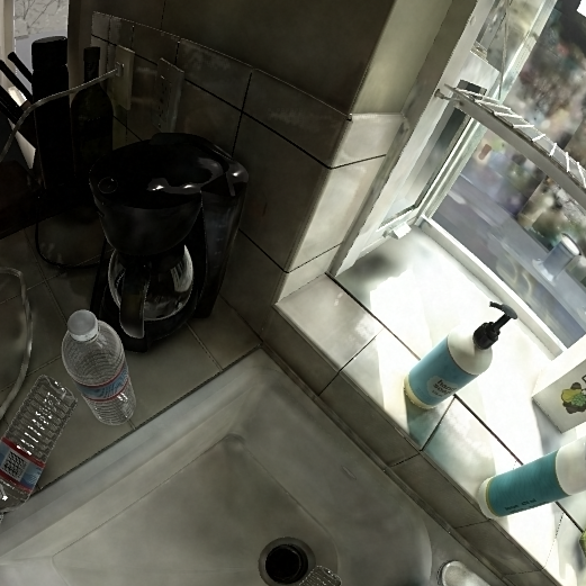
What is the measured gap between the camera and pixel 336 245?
1.641 feet

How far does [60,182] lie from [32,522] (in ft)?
1.999

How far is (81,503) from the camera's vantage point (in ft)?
1.041

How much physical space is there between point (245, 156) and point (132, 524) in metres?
0.635

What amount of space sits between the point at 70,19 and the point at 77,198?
59.8 centimetres

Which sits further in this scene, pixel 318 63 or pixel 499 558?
pixel 499 558

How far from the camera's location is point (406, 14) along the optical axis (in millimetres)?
221

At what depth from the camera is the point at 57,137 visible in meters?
0.503

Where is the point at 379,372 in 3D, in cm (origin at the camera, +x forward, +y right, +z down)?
(45.5, 11.8, 10.8)

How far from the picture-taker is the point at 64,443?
347 millimetres

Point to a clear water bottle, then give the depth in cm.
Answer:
[36, 434], 29.6 cm

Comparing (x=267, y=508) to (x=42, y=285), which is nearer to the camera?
(x=42, y=285)

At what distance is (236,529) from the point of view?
552 mm

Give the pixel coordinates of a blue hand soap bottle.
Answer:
(440, 378)

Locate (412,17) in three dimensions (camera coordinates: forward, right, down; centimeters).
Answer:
(22.9, 10.8, -24.3)

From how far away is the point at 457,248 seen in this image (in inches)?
26.99

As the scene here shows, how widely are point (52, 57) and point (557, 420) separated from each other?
107.1 cm

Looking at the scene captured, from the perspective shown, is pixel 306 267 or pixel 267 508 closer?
pixel 306 267

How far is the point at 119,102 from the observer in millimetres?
530
